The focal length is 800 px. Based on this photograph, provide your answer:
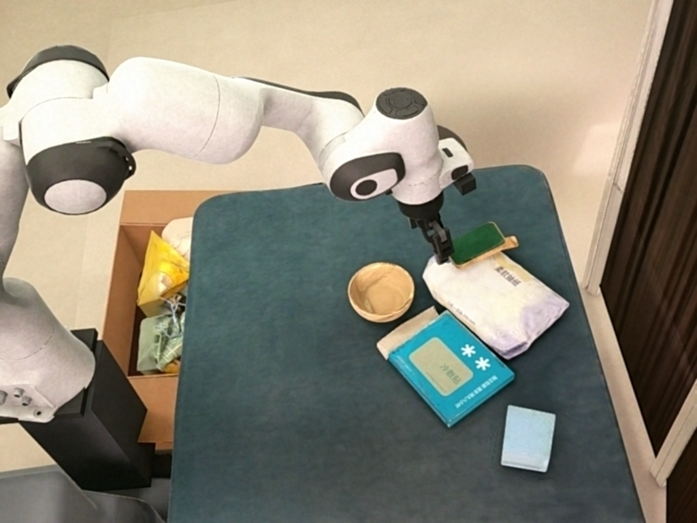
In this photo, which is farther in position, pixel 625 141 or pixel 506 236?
pixel 625 141

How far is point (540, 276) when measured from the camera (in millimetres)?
1451

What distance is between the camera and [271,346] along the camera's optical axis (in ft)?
4.655

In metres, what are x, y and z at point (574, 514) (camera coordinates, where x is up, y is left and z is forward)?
(-0.374, -0.334, 1.188)

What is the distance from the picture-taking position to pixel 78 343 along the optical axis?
1397 millimetres

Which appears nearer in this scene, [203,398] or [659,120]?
[203,398]

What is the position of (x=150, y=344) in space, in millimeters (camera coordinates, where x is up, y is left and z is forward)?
(-192, 457, 1849)

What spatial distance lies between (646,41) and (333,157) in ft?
2.790

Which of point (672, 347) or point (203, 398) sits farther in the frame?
point (672, 347)

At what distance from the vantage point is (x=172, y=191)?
2.134m

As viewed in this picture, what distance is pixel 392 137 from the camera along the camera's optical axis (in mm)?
1102

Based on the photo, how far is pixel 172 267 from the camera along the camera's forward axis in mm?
1931

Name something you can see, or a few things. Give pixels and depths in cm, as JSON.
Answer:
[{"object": "tissue packet", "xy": [478, 294], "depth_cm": 138.7}, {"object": "light blue cube", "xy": [519, 446], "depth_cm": 120.2}, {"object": "wooden bowl", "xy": [385, 291], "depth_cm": 145.9}]

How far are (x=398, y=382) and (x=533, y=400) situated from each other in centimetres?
22.3

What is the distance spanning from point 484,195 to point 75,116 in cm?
88.7

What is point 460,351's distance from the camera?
53.25 inches

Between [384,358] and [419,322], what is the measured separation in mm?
90

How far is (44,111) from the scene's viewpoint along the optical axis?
91.3cm
